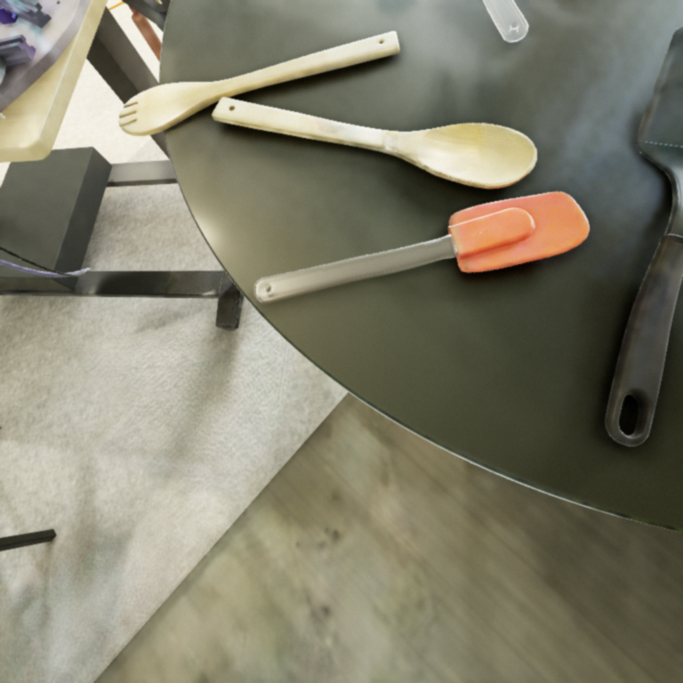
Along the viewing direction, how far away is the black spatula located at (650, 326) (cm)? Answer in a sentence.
The camera's distance to the black spatula located at (650, 326) comes out to 25.4 centimeters.
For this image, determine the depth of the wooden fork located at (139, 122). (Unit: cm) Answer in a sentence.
Along the camera's viewing axis, the wooden fork located at (139, 122) is 41.3 centimeters out.
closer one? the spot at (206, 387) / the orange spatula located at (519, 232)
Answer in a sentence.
Between the orange spatula located at (519, 232) and the spot at (206, 387), the nearer to the camera turns out to be the orange spatula located at (519, 232).
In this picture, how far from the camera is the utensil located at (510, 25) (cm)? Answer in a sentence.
The camera is separated from the utensil located at (510, 25) by 35.7 centimeters.
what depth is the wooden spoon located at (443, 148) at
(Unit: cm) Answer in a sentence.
The wooden spoon located at (443, 148) has a depth from the camera of 33.5 centimeters.
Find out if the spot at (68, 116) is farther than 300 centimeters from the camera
no
